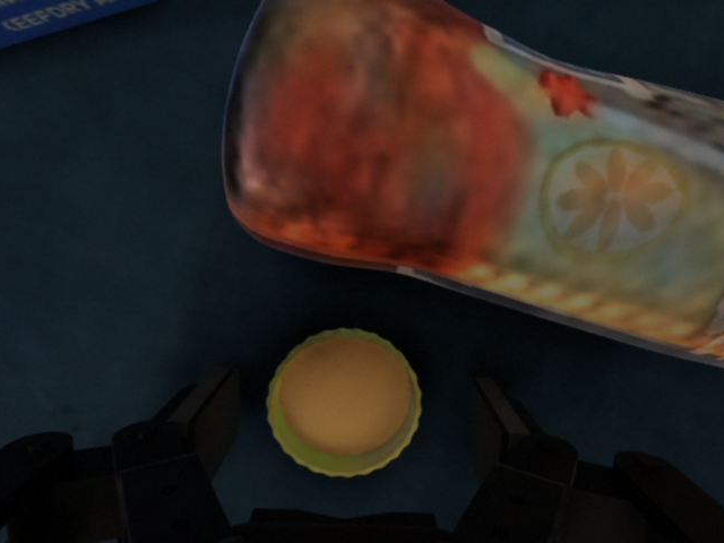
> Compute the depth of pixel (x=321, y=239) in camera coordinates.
9.7 cm
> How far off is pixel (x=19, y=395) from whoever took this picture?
15.7 cm
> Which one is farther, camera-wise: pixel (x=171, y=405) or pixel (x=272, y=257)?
pixel (x=272, y=257)
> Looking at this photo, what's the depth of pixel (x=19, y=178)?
14.6 cm
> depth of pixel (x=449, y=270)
10.1 cm
